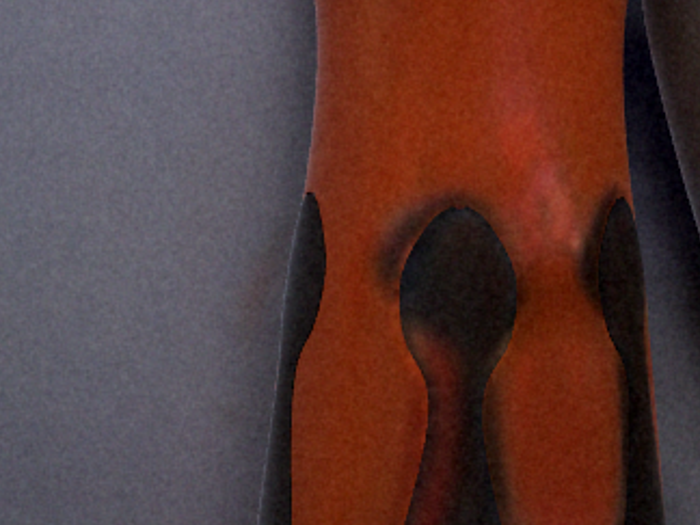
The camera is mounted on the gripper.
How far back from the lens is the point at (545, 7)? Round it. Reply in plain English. The distance between the lens and the point at (545, 7) is 4 inches.
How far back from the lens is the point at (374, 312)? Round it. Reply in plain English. The distance between the lens and the point at (374, 312) is 4 inches.
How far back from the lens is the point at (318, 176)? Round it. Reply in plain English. The distance between the lens and the point at (318, 176) is 4 inches.
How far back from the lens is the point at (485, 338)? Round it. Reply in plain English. The distance between the lens and the point at (485, 338) is 4 inches.
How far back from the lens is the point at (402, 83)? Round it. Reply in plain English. The distance between the lens and the point at (402, 83) is 4 inches.
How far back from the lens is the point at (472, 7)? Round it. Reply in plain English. The distance between the lens and the point at (472, 7) is 4 inches.
